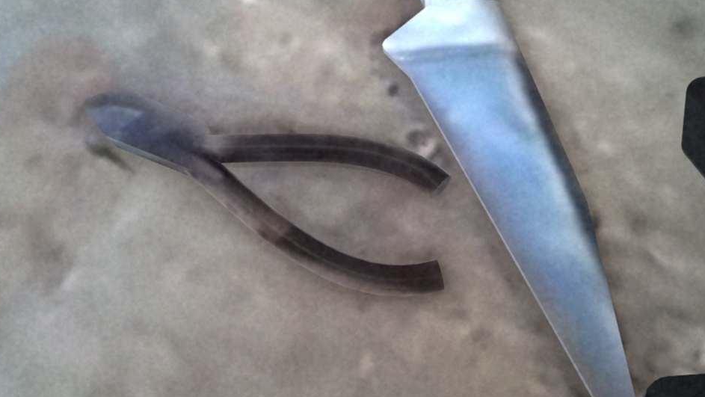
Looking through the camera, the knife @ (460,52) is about 0.286 m away.
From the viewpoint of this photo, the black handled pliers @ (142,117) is 0.283 m away.
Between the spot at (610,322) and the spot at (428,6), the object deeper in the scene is the spot at (428,6).
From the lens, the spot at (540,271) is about 0.252 m away.
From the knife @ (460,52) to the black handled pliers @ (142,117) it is 0.128 m.
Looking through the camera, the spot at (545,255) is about 0.254 m away.
